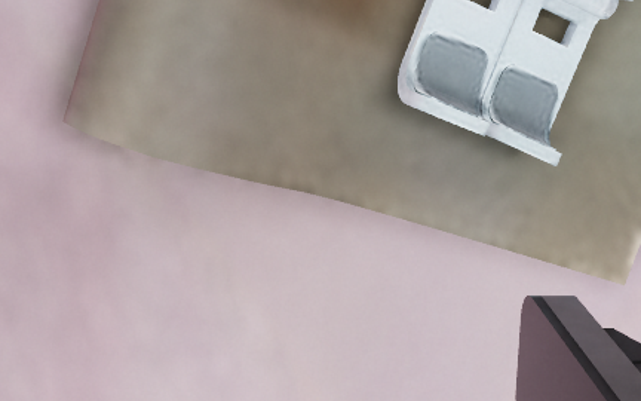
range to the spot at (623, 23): 331 millimetres
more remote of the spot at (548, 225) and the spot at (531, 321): the spot at (548, 225)
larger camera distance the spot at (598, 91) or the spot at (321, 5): the spot at (598, 91)
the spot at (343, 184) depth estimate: 307 millimetres
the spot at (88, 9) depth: 271 millimetres
